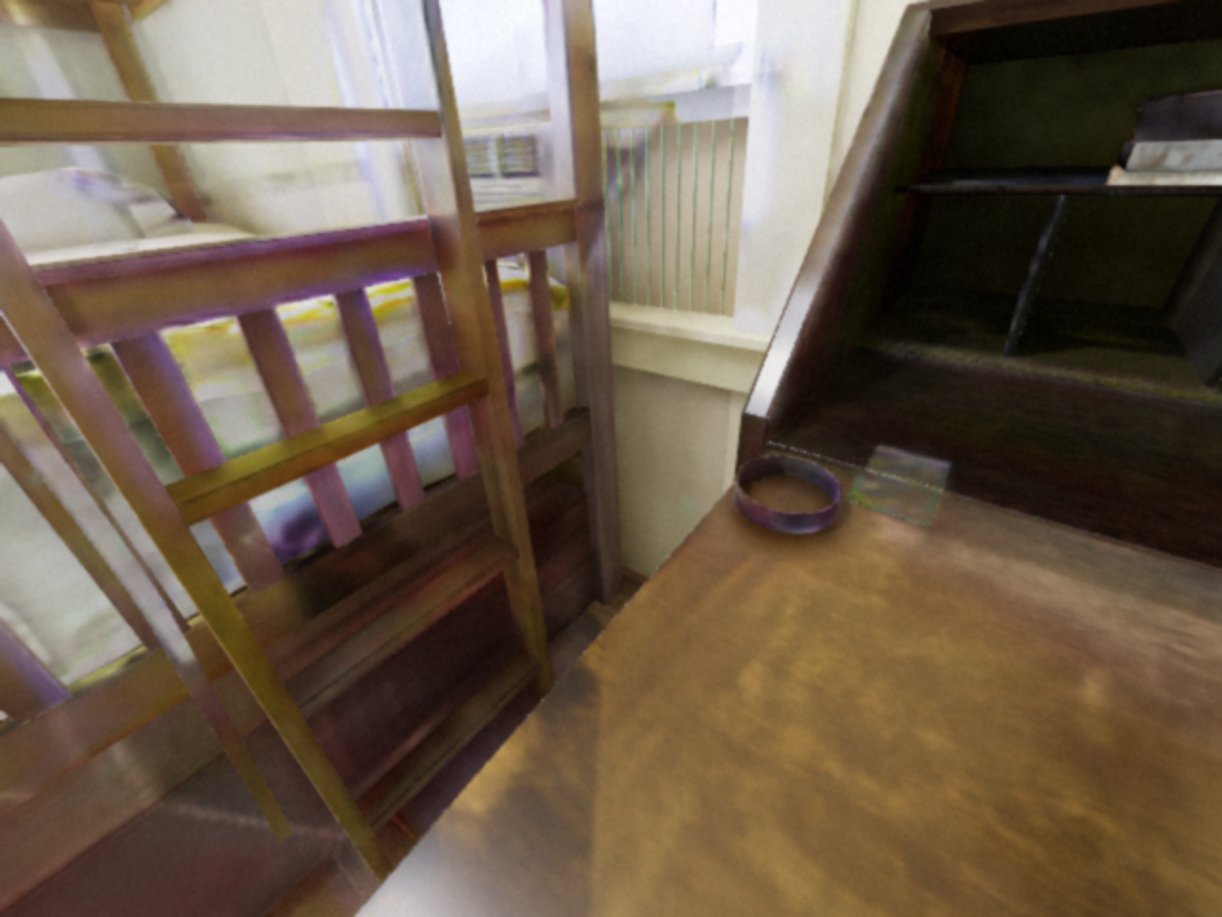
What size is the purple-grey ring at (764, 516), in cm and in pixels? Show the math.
Real size ≈ 5.9 cm
Edge pixels: (735, 488), (840, 500)
Apparent size = √((840 − 735)² + (500 − 488)²) = 106 px
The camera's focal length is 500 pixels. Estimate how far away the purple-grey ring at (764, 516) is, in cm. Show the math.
Distance = focal length × real size / apparent size = 500 × 5.9 / 106 = 27.8 cm
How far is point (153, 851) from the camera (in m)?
0.62
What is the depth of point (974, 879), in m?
0.14
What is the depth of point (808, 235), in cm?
73.3
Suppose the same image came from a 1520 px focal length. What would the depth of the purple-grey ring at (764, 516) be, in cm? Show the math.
Distance = focal length × real size / apparent size = 1520 × 5.9 / 106 = 84.6 cm
